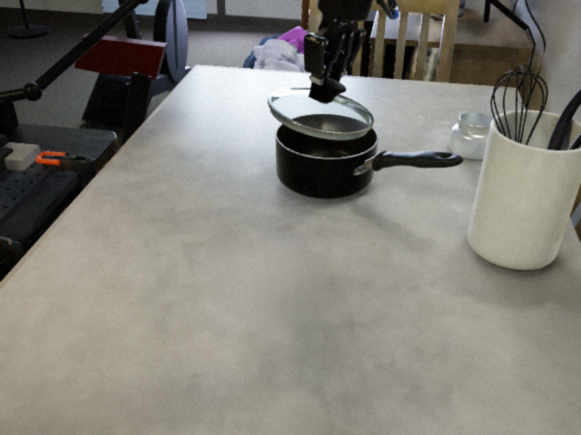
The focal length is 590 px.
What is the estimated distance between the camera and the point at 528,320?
712mm

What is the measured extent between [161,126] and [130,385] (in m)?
0.64

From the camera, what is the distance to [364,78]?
4.531 feet

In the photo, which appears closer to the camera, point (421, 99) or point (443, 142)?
point (443, 142)

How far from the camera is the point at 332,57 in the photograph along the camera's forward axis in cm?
85.1

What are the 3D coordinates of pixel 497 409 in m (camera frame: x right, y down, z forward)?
(0.209, 0.195, 0.603)

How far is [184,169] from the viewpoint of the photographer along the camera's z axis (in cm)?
100.6

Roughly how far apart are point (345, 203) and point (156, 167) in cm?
33.1

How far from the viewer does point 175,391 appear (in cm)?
61.5

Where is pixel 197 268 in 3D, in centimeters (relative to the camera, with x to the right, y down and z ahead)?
(-12.3, 6.8, 78.5)

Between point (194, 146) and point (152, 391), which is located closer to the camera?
point (152, 391)

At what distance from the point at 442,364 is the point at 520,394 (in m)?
0.08

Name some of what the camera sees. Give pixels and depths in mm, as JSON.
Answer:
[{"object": "black pot", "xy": [354, 165], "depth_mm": 897}, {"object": "silver container", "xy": [480, 120], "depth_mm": 1041}, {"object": "wooden chair", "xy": [448, 10], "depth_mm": 1685}, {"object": "glass lid", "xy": [329, 115], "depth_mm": 874}]

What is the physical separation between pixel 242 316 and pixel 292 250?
14.6cm

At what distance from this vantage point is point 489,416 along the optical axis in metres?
0.59

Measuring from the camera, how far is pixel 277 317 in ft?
2.33

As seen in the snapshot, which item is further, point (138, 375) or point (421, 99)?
point (421, 99)

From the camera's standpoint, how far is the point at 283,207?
0.91m
